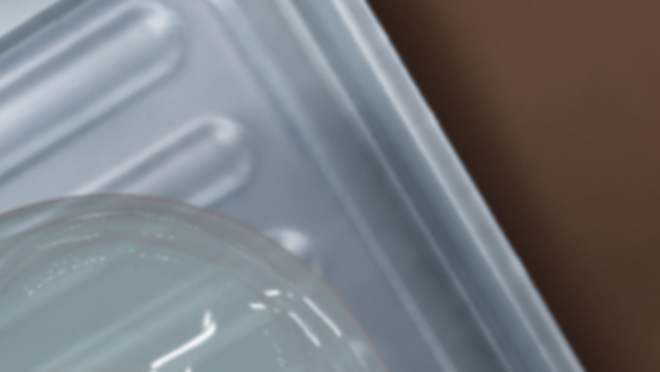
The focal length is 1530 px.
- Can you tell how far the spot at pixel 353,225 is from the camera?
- 0.234 meters
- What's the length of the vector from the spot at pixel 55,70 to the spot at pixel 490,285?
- 0.072 meters
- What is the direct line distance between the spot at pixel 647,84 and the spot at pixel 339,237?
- 0.052 meters
